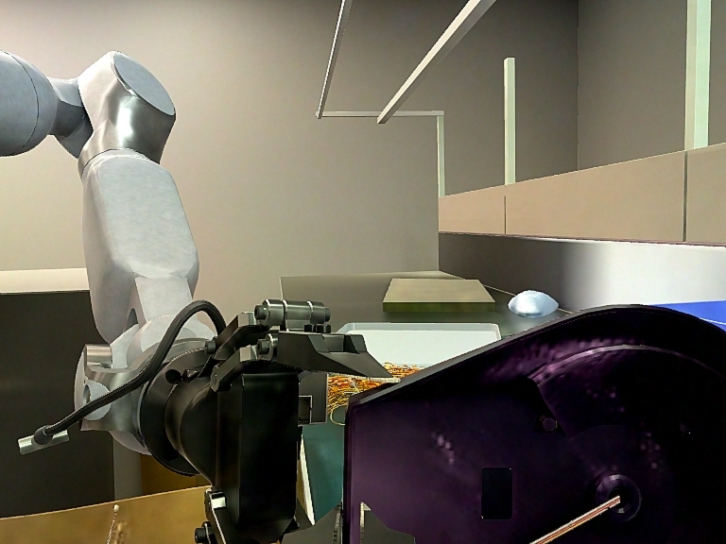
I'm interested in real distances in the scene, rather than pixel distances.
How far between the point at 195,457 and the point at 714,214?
1130mm

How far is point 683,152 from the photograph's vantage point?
3.802ft

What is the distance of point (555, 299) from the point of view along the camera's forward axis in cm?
175.5

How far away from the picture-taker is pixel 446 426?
17.2 cm

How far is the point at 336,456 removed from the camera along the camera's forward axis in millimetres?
676

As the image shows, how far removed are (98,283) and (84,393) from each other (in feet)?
0.42

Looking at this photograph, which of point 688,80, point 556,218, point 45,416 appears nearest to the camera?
point 688,80

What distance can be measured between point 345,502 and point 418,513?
0.04 meters

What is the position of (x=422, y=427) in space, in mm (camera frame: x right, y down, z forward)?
(18, 47, 171)

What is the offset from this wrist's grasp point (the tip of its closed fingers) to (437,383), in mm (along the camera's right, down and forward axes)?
(25, -33, 6)

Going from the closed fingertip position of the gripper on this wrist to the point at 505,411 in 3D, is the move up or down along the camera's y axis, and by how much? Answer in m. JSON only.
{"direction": "up", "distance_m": 0.024}

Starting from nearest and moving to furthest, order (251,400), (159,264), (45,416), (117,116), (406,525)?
(406,525) < (251,400) < (159,264) < (117,116) < (45,416)

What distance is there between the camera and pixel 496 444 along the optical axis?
17.4 cm

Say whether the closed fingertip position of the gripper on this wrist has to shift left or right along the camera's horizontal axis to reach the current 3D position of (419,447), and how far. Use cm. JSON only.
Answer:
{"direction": "right", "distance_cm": 2.0}

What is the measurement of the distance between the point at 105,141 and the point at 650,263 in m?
1.16

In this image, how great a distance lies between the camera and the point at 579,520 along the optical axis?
0.545 feet

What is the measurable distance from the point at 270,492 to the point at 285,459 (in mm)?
13

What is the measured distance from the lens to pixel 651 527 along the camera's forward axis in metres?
0.17

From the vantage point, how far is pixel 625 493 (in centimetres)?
17.1

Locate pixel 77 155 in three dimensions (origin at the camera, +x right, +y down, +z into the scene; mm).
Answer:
(-302, -124, 602)

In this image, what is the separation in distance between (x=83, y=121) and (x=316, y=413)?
0.41 metres

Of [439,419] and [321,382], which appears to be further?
[321,382]

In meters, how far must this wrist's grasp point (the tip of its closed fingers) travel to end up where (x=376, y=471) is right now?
0.01

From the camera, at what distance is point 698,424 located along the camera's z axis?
0.562 ft

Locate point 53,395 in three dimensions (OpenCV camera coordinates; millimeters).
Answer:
(-764, 305, 1401)

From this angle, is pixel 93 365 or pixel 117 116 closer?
pixel 93 365

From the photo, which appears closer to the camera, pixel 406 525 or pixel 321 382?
pixel 406 525
